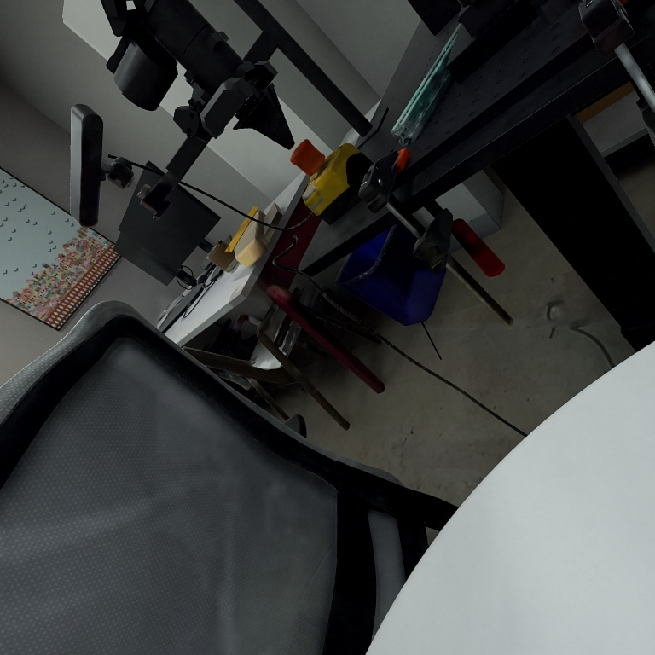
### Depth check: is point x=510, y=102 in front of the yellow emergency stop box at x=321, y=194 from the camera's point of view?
Yes.

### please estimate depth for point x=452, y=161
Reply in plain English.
I'd say 368 mm.

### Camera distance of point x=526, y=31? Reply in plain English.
It's about 379 mm away.

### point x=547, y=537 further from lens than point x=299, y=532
No.

